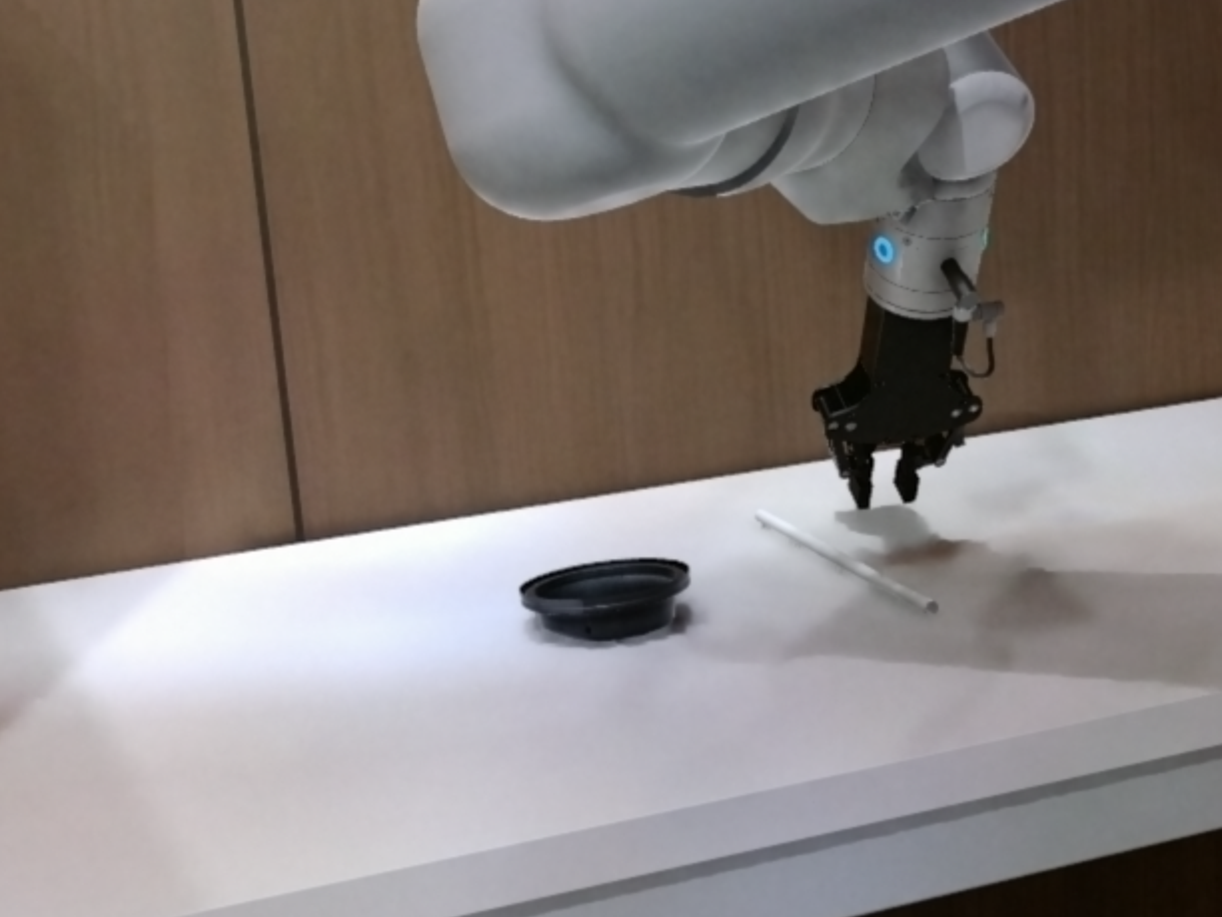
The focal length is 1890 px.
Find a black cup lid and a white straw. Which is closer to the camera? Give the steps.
Black cup lid: at (562, 610), depth ~ 94.4 cm
White straw: at (797, 538), depth ~ 109.9 cm
Compare the depths: 94.4 < 109.9
Closer: black cup lid
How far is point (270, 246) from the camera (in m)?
1.162
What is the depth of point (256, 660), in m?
0.968
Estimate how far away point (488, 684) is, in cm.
90.5
